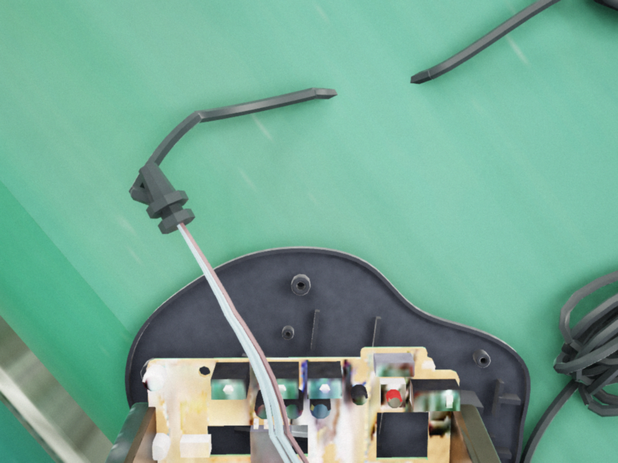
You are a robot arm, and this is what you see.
which of the surface at (365, 358) and the surface at (300, 346) does the camera see from farther away Answer: It's the surface at (300, 346).
Given the surface at (304, 278) and the surface at (317, 398), return the one farther from the camera. Answer: The surface at (304, 278) is the more distant one.
How far is the surface at (305, 336) away from the surface at (365, 358)? Answer: Close to 3.0 centimetres.
